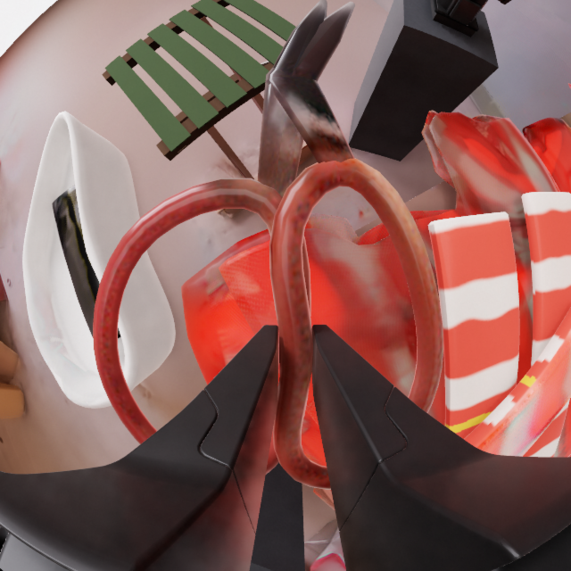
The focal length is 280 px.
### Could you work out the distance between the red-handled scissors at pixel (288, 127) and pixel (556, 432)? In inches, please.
~14.2in.

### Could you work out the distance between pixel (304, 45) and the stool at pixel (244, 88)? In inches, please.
~13.4in.

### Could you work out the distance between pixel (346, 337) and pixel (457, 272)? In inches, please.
~3.4in.

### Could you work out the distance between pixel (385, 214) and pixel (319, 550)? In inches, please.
~42.5in.

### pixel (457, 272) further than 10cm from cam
Yes.

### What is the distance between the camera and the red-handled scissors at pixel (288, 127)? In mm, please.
~73mm.

